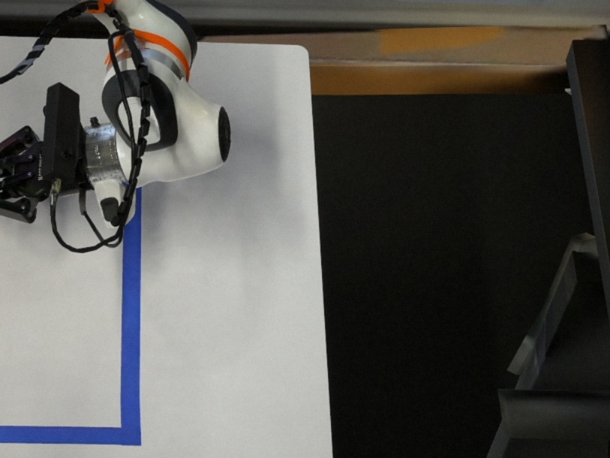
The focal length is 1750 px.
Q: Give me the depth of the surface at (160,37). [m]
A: 2.11 m or so.
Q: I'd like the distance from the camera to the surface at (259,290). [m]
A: Maybe 2.27 m.
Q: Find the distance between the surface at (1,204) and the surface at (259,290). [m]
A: They're about 0.35 m apart.
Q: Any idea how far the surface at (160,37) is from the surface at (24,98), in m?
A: 0.36 m
